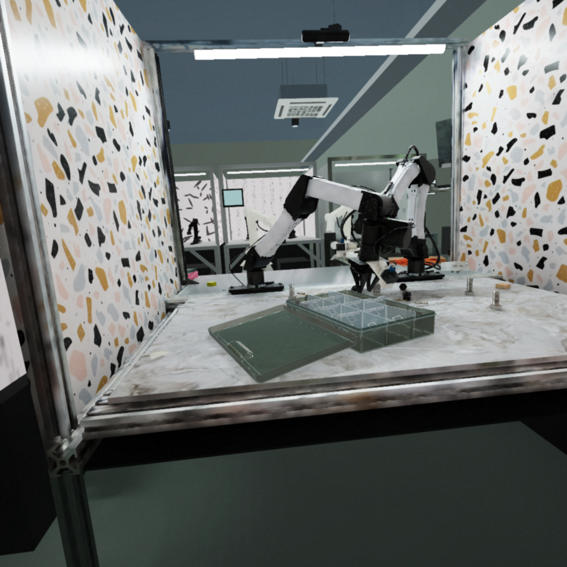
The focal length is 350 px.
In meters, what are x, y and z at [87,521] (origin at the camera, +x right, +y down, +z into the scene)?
(-0.295, 0.357, 0.520)

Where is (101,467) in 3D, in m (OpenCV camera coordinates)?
(-0.250, 0.253, 0.476)

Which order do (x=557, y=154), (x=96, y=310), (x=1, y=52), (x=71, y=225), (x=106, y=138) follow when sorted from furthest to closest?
(x=557, y=154) > (x=106, y=138) > (x=96, y=310) > (x=71, y=225) > (x=1, y=52)

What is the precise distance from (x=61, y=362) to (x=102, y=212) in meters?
0.406

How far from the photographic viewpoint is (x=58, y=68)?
0.646 m

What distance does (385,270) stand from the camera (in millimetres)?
903

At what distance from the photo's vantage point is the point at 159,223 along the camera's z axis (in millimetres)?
1249

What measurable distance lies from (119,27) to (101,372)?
41.59 inches

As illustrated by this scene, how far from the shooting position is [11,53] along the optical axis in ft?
1.351

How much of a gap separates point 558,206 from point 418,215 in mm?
405

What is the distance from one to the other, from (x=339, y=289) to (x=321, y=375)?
693mm

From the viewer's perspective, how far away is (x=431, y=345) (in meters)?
0.651

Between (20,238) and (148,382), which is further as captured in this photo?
(148,382)

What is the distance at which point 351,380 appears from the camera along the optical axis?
54.9cm

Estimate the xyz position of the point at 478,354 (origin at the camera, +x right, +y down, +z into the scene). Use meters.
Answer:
(0.337, 0.123, 0.599)

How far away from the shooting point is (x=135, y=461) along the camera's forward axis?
483 millimetres

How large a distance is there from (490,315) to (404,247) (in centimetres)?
25.8

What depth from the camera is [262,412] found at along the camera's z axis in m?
0.516

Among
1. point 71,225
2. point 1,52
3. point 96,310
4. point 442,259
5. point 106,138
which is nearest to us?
point 1,52

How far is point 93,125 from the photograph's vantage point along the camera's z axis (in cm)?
78.7

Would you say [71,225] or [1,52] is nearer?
[1,52]

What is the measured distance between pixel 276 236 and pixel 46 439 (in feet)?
2.690

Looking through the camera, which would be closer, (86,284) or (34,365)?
(34,365)
